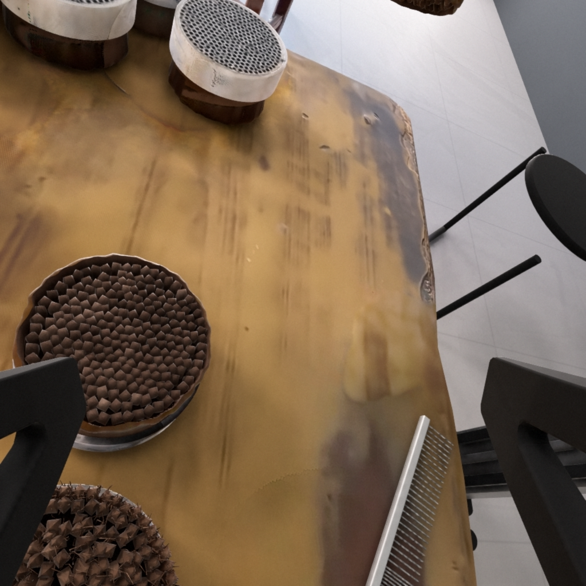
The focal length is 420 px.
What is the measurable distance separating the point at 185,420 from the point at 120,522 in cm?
7.3

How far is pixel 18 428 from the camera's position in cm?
7.1

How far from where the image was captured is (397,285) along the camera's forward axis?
32.7cm

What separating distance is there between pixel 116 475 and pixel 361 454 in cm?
13.7

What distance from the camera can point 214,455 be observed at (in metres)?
0.217

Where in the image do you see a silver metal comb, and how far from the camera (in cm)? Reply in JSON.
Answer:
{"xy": [381, 553], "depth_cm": 22.5}

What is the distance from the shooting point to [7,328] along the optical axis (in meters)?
0.203

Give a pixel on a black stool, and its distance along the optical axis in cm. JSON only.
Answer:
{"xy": [560, 207], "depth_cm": 110.9}

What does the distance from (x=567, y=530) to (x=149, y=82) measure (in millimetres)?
350

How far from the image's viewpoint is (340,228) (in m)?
0.329

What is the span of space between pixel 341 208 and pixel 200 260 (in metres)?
0.133

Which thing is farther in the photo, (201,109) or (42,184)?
(201,109)

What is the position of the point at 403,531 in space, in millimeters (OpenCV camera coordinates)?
(64, 138, 241)

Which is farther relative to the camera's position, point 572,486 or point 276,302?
point 276,302

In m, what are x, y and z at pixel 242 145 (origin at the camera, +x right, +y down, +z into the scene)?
(-0.039, -0.115, 0.325)

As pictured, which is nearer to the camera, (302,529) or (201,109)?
(302,529)

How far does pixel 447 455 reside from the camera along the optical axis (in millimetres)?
277

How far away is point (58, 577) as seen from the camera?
135 mm

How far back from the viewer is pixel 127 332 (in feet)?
0.596
